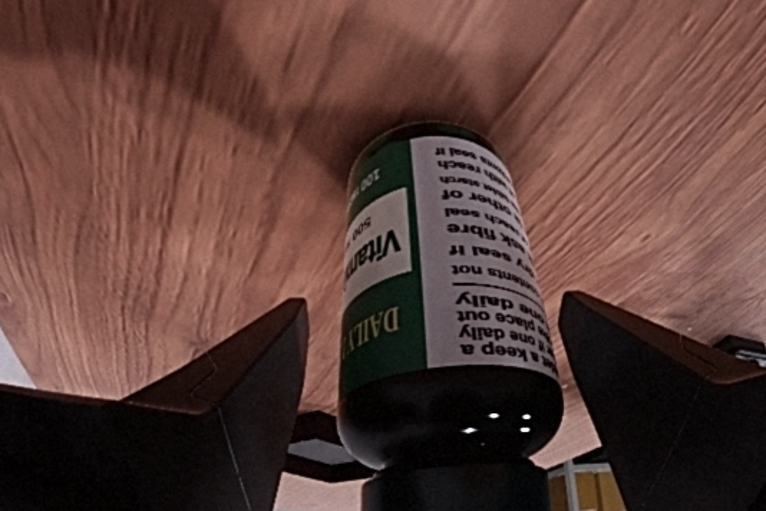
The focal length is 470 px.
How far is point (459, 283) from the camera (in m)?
0.088
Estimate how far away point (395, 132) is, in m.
0.122
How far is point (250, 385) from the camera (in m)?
0.070
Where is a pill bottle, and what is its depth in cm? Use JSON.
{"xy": [449, 319], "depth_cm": 8.3}
